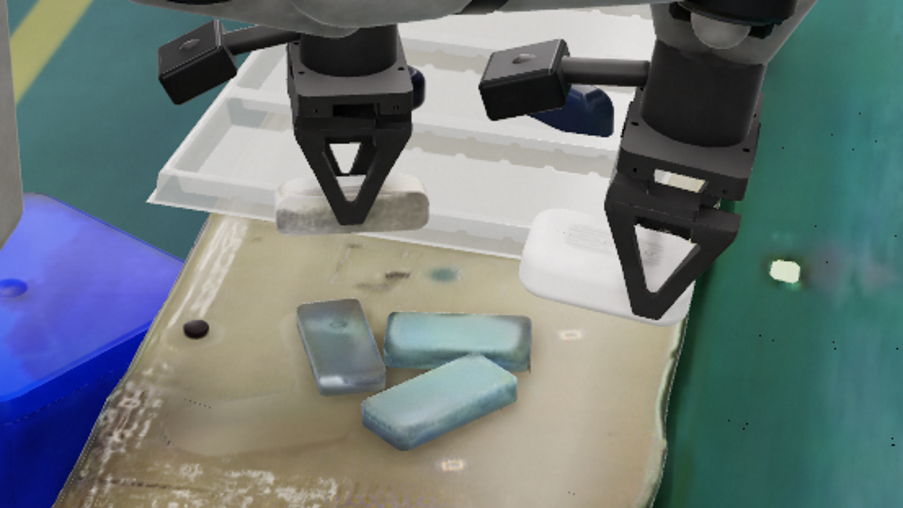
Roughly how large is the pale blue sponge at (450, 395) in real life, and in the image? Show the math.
Actual span ≈ 8.8 cm
Edges: (372, 431), (507, 371)
Span in pixels = √((507 - 372)² + (431 - 371)²) = 148 px
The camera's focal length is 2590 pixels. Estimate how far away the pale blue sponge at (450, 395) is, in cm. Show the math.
Depth = focal length · actual span / span in pixels = 2590 · 8.8 / 148 = 154.0 cm
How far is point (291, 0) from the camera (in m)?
1.04
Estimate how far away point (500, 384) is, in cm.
146.8
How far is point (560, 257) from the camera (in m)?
1.34
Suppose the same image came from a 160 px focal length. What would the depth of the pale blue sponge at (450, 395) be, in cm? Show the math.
Depth = focal length · actual span / span in pixels = 160 · 8.8 / 148 = 9.5 cm
